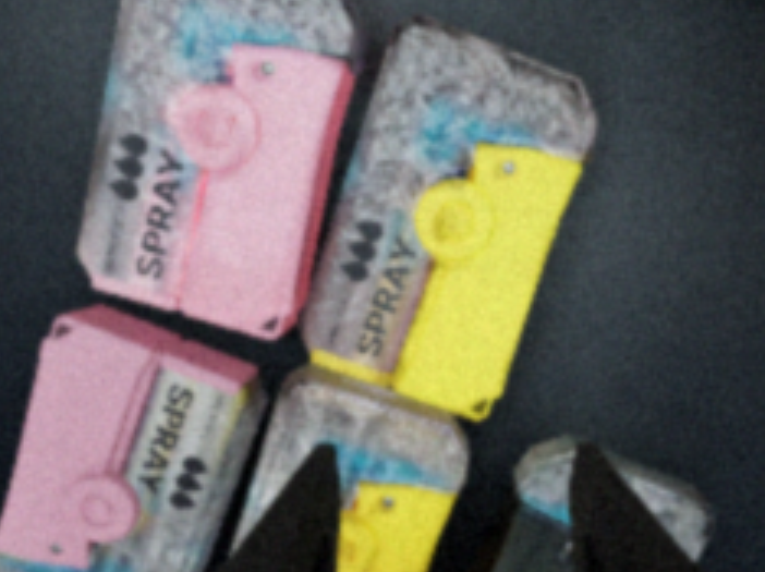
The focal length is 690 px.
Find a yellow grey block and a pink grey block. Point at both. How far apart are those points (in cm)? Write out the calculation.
Yellow grey block: at (442, 295), depth ≈ 18.1 cm
Pink grey block: at (184, 145), depth ≈ 17.0 cm
Gap in the image plane ≈ 7.2 cm
Depth gap = 18.1 - 17.0 = 1.1 cm
Total distance = sqrt(gap in the image plane^2 + depth gap^2) = sqrt(7.2^2 + 1.1^2) = 7.3 cm
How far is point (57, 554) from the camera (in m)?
0.195
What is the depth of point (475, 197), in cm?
17.4
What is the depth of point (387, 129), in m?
0.173
